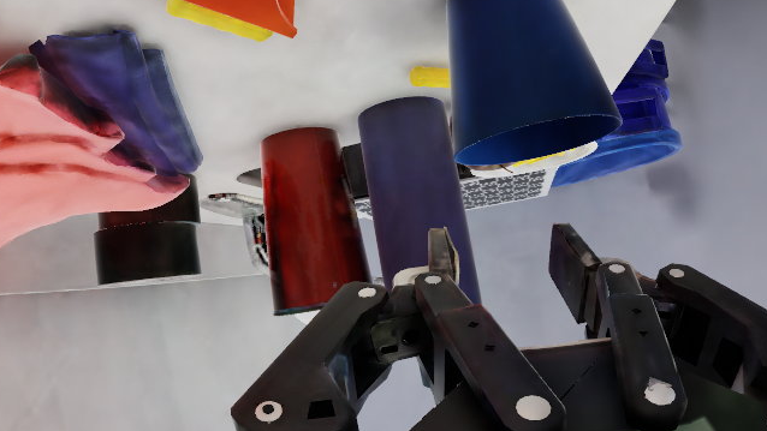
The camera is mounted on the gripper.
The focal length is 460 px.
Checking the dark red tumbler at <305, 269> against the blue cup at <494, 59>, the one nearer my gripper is the blue cup.
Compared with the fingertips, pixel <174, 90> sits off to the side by 17.1 centimeters to the left.
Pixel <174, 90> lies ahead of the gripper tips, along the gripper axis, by 9.2 centimeters.
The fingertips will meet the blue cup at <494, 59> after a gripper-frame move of 0.1 centimeters to the right, 7.0 centimeters up and 2.9 centimeters forward.
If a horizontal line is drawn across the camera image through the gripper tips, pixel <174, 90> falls above it.
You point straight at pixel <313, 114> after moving 10.7 centimeters to the left and 2.4 centimeters up.
